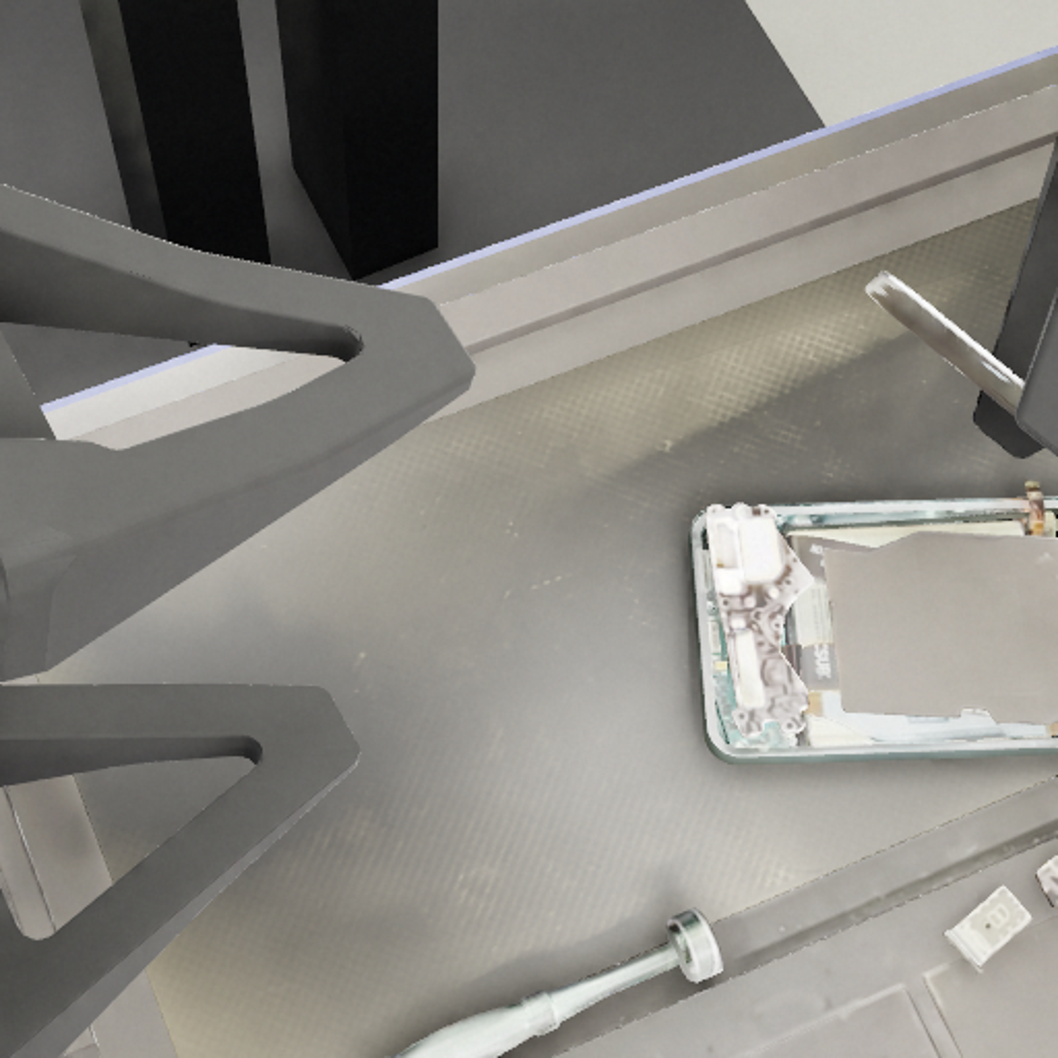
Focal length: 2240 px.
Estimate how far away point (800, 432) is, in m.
0.601
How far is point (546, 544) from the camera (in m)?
0.585
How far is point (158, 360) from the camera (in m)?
1.171
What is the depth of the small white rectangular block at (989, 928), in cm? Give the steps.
Actual size ≈ 1.1 cm
Opposite edges: (973, 909), (1004, 946)
Size in the image = sqrt((1004 - 973)^2 + (946 - 909)^2) = 48 px
Depth = focal length * actual size / size in the image = 2240 * 1.1 / 48 = 51.3 cm
